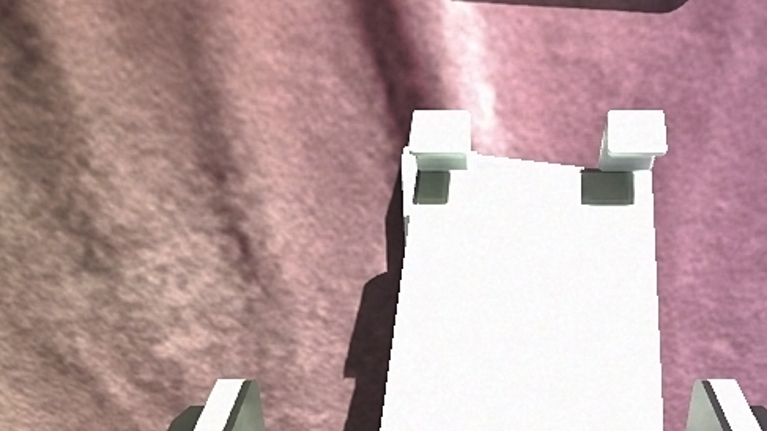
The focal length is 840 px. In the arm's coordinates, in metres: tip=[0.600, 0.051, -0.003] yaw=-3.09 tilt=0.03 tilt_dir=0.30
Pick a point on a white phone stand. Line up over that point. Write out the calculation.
White phone stand: at (509, 243)
Where the gripper would land: (476, 343)
Error right in the image ≈ 0.008 m
Error up in the image ≈ 0.014 m
Image right, in the arm's axes = (cos(yaw), sin(yaw)) = (cos(-3.09), sin(-3.09)) = (-0.999, -0.052)
Image up, in the arm's axes = (-sin(yaw), cos(yaw)) = (0.052, -0.999)
Move = error right · image right + error up · image up = 0.008 · (-0.999, -0.052) + 0.014 · (0.052, -0.999) = (-0.007, -0.014) m
Goal = tip + move = (0.600, 0.051) + (-0.007, -0.014) = (0.593, 0.037) m
Length of the move = √((-0.007)² + (-0.014)²) = 0.016 m
Lined up before moving (within 0.02 m)? 0.016 < 0.02, so yes
